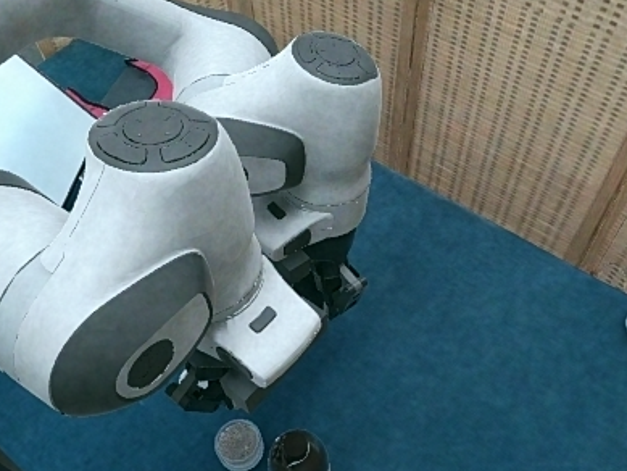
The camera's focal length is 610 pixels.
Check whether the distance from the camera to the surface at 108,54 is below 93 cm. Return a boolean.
false
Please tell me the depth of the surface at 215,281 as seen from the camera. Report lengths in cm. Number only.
38.3
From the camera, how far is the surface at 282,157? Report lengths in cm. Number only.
49.5
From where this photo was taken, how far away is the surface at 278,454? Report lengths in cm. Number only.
60.2
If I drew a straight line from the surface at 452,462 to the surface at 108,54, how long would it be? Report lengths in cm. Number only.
104.1
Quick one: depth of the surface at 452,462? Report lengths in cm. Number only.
75.4
